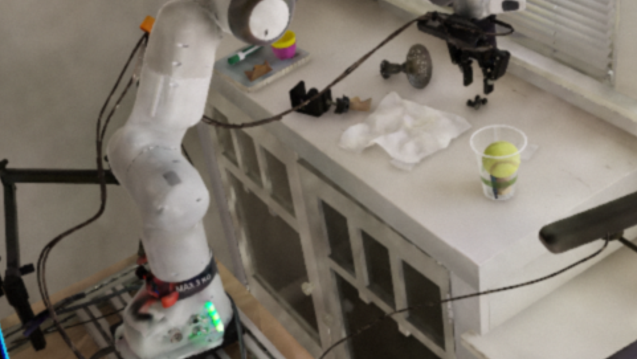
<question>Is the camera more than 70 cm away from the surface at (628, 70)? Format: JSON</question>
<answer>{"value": true}</answer>
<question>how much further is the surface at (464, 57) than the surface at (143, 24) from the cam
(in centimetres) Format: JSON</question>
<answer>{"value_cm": 32}</answer>
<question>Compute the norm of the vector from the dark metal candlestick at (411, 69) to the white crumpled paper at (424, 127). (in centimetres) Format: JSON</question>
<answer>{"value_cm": 18}</answer>
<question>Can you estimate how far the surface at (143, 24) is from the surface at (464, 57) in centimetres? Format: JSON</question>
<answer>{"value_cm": 65}</answer>
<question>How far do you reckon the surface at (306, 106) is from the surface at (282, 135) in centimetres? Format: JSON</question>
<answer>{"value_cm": 9}</answer>
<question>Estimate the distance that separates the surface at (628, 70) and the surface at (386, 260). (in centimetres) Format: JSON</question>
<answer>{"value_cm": 58}</answer>
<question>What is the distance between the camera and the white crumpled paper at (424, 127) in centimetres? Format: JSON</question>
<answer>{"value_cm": 183}</answer>
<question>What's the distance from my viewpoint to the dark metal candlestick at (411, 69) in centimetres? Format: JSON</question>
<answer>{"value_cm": 196}</answer>
